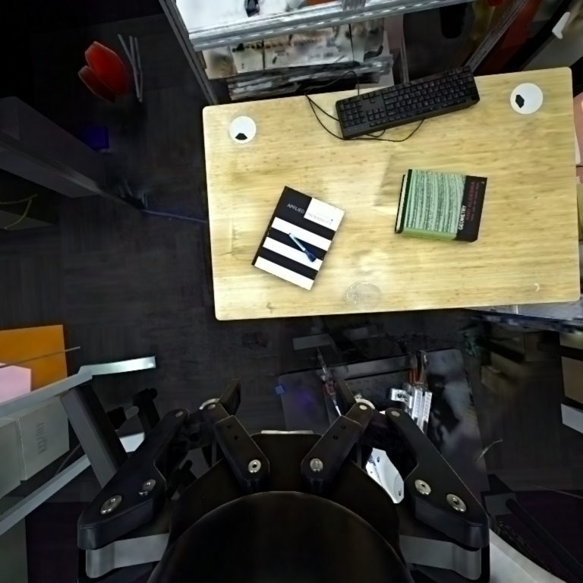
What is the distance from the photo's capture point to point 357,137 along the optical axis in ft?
1.973

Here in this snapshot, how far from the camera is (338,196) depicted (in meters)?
0.607

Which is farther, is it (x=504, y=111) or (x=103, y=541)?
(x=504, y=111)

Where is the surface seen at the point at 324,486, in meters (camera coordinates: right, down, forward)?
(0.013, 0.075, 0.069)

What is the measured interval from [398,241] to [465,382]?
0.491 metres

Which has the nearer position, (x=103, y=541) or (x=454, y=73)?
(x=103, y=541)

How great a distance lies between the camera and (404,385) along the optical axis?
55.4 cm

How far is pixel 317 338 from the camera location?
4.019 feet

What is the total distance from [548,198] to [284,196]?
0.856 metres

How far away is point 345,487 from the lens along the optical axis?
71 mm

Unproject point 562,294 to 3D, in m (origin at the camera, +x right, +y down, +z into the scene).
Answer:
(0.882, 0.011, 0.580)

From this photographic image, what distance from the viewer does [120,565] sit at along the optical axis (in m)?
0.060

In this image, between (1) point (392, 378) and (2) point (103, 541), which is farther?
(1) point (392, 378)

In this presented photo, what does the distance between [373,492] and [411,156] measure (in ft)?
2.721

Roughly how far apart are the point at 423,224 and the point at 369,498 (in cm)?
69.5

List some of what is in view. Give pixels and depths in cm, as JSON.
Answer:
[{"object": "glass", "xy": [372, 300], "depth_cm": 52.3}, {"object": "black keyboard", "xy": [454, 82], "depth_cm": 56.7}]

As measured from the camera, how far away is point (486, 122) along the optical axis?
0.582 m

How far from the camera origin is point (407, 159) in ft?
1.951
